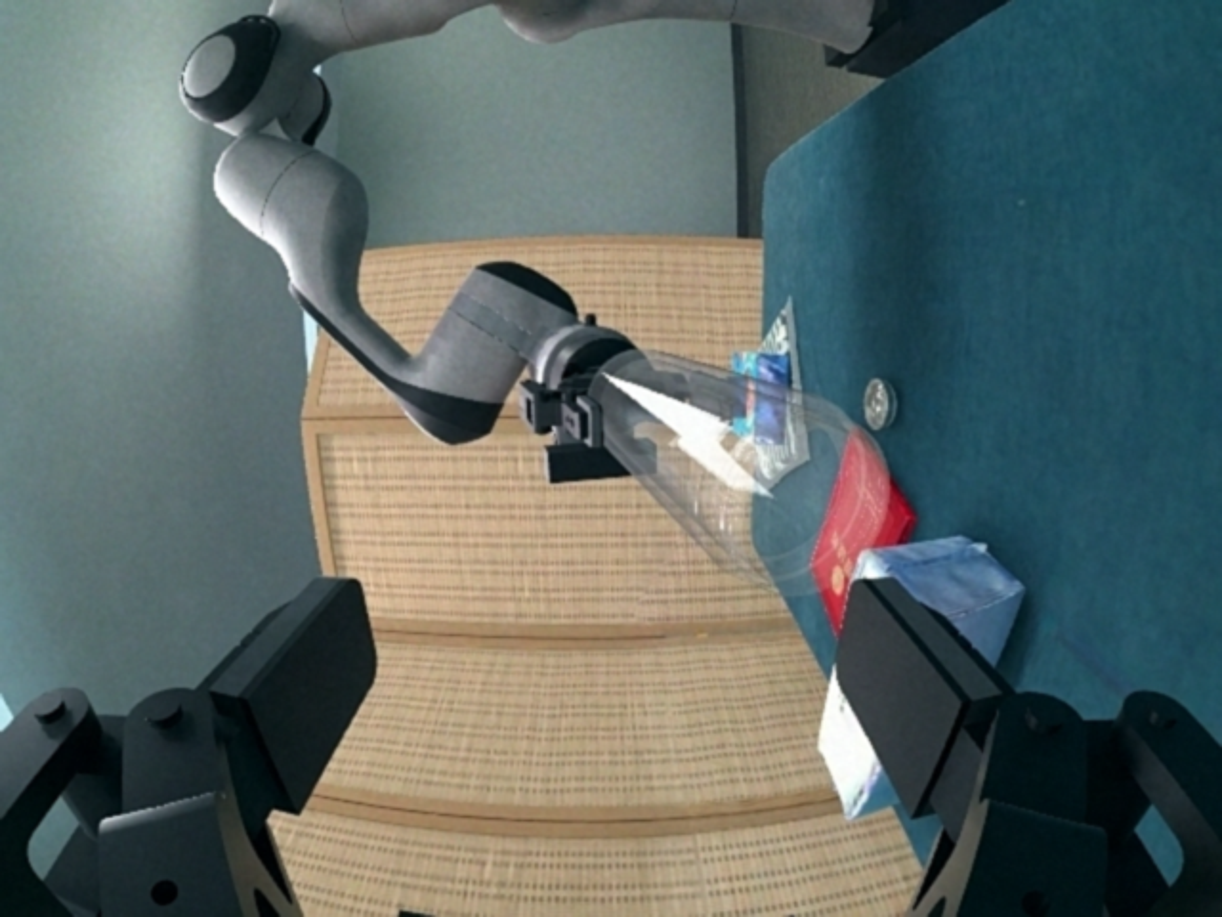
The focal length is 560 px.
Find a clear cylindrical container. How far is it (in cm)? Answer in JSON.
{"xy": [810, 463], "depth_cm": 21.4}
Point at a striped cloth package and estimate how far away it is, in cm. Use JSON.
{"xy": [772, 344], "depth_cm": 85.9}
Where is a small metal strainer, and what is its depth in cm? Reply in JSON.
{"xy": [881, 411], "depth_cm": 52.6}
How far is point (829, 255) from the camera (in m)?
0.64
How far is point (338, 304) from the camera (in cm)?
47.4
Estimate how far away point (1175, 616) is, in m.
0.17
